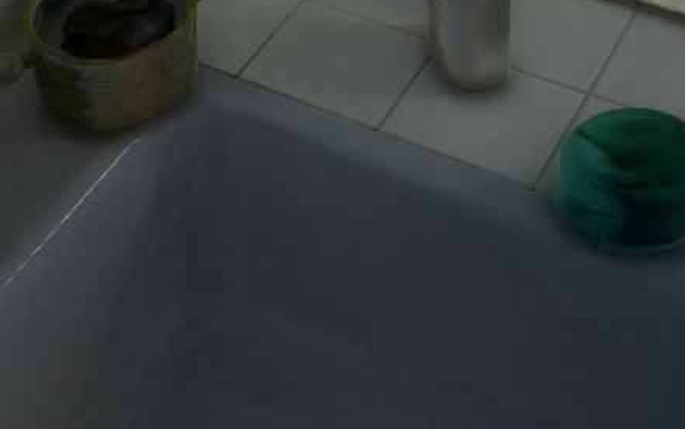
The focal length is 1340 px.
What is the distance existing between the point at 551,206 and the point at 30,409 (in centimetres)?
36.9

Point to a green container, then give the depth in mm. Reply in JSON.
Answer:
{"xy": [618, 178], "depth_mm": 827}

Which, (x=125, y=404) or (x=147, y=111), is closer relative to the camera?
(x=147, y=111)

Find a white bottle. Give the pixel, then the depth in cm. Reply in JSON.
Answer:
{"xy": [475, 46], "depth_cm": 92.6}

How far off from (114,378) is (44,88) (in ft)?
0.75

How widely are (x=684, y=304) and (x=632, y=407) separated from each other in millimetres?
107

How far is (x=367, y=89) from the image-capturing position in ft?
3.13

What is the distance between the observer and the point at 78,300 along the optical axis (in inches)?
35.16

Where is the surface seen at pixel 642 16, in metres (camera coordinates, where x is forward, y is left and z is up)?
(1.030, -0.224, 0.149)

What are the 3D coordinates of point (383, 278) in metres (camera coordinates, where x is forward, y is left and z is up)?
(0.957, -0.029, -0.046)

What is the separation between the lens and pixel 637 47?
100.3cm

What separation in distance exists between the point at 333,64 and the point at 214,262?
0.18m

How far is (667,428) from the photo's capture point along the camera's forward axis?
908 mm

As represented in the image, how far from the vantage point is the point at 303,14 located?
3.313 ft

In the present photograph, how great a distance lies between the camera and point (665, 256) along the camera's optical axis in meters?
0.86

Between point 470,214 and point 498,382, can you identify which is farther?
point 498,382

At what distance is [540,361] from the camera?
3.063ft

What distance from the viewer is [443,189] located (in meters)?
0.89
